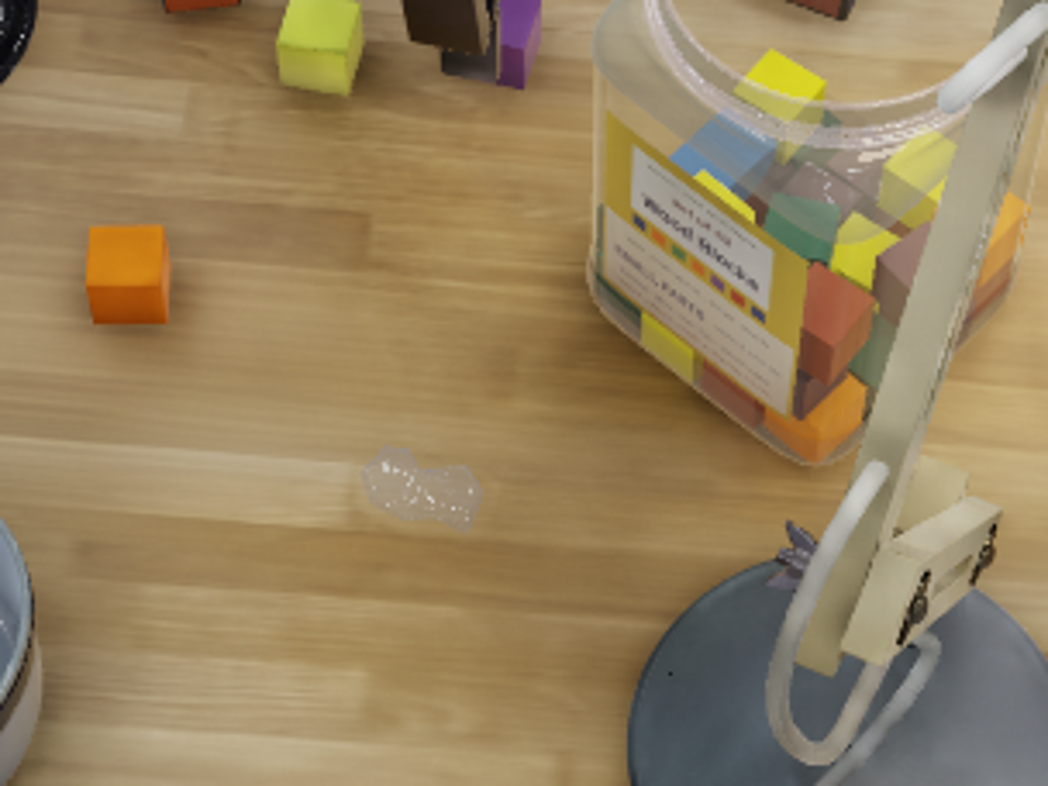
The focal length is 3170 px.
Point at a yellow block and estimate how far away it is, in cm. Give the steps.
Location: (336, 49)
Edge pixels: (279, 36), (361, 50)
Apparent size = √((361 - 279)² + (50 - 36)²) = 83 px
Physical size ≈ 3.2 cm
Distance = focal length × physical size / apparent size = 3170 × 3.2 / 83 = 122.2 cm
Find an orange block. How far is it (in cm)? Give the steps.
Location: (118, 284)
Edge pixels: (127, 227), (127, 323)
Apparent size = 323 - 227 = 96 px
Physical size ≈ 3.4 cm
Distance = focal length × physical size / apparent size = 3170 × 3.4 / 96 = 112.3 cm
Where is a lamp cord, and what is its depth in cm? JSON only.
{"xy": [842, 773], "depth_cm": 100.3}
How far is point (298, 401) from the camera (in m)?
1.13
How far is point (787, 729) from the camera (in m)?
0.82
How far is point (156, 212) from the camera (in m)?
1.17
